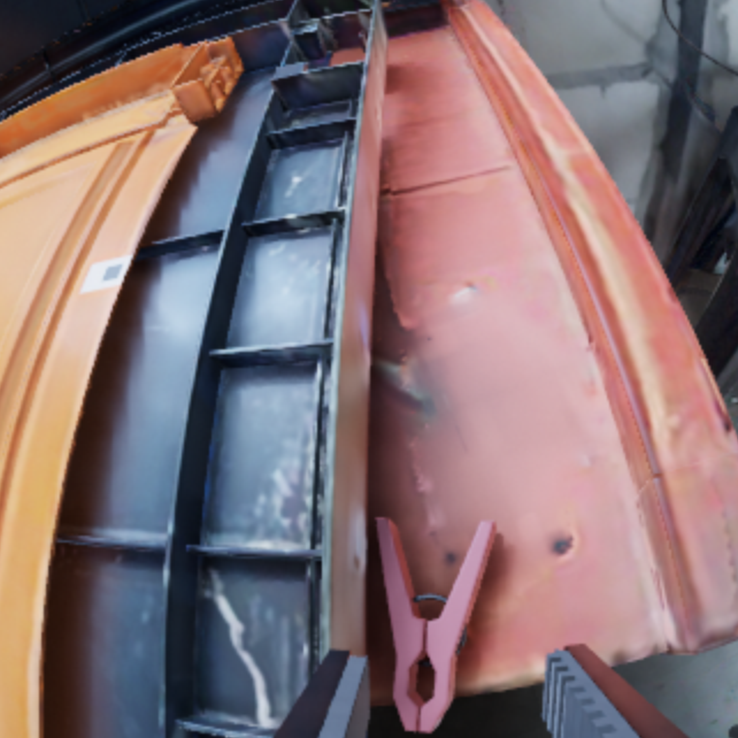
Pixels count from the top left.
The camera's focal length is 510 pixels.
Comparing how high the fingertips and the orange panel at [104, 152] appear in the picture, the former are lower.
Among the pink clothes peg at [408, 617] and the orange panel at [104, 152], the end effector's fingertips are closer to the pink clothes peg.
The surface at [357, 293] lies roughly 10.1 centimetres from the fingertips.
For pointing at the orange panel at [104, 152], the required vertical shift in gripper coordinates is up.
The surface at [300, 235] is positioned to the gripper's left.
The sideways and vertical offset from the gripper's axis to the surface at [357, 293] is 2.4 centimetres to the left and 8.4 centimetres up.
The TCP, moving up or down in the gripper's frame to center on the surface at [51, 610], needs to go 1.4 centimetres down.
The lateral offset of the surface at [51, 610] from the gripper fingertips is 12.5 centimetres to the left.
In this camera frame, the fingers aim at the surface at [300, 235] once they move up.
